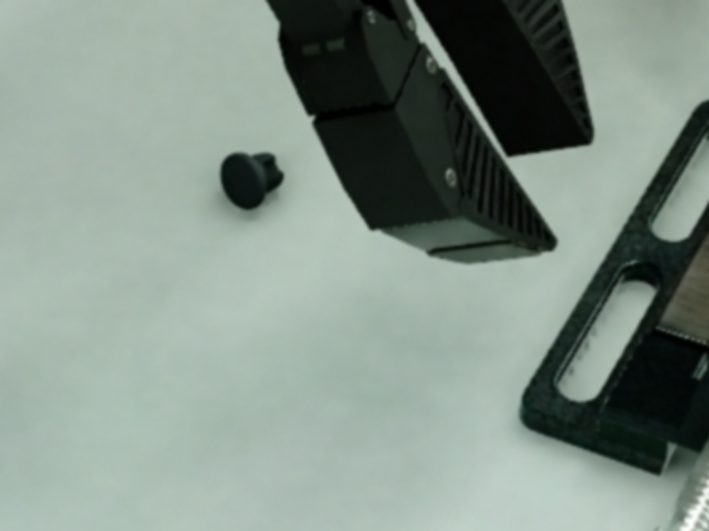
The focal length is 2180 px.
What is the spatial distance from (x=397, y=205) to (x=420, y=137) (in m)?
0.020

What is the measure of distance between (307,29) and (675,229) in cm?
21.4

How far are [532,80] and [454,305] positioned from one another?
4.36 inches

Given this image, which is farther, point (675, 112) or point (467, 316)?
point (675, 112)

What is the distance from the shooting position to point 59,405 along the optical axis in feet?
2.151

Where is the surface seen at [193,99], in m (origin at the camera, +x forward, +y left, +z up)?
(0.747, 0.055, 0.057)

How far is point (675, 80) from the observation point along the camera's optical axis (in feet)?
2.429

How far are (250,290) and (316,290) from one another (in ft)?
0.068

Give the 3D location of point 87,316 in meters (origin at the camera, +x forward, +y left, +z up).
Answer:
(0.680, 0.082, -0.016)

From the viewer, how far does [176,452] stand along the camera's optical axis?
64.1 cm

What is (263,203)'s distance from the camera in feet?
2.329

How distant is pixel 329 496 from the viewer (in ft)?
2.055

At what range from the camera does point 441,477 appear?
24.74 inches

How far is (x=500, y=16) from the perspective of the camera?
1.870 feet

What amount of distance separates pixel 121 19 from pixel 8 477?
0.205 m

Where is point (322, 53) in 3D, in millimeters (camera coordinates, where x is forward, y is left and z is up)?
(518, 8, 50)

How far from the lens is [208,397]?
654mm

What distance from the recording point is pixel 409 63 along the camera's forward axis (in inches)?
20.65

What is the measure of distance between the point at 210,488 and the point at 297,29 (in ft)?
0.549
